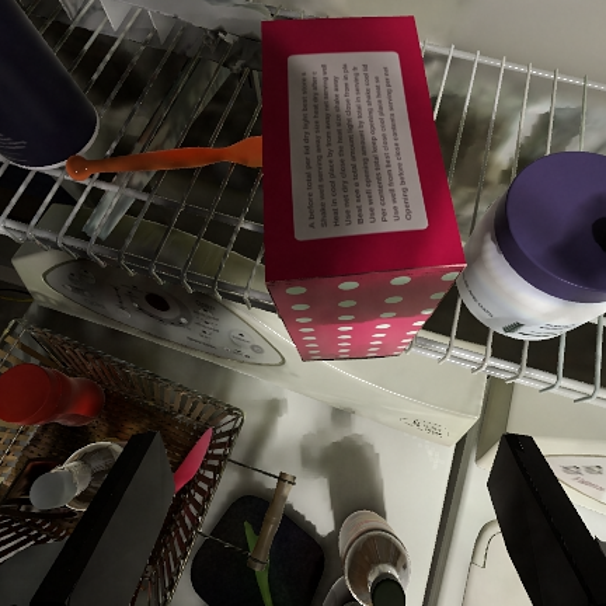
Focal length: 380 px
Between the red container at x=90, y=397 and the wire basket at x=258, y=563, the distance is 0.310 m.
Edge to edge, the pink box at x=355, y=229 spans 0.066 m.
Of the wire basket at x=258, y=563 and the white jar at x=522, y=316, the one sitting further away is the wire basket.
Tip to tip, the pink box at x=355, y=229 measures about 0.171 m.
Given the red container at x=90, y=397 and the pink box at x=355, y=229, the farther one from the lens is the red container.
